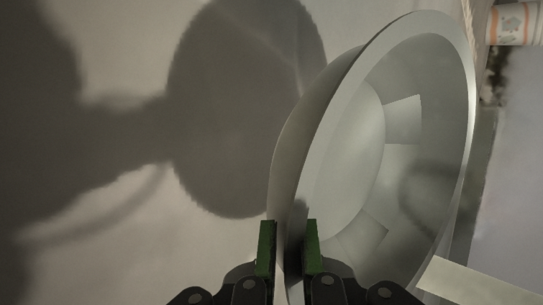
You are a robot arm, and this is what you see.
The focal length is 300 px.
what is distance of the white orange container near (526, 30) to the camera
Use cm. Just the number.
137.3
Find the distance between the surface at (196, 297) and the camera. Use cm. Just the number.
10.8
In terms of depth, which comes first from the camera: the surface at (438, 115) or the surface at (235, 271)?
surface at (235, 271)
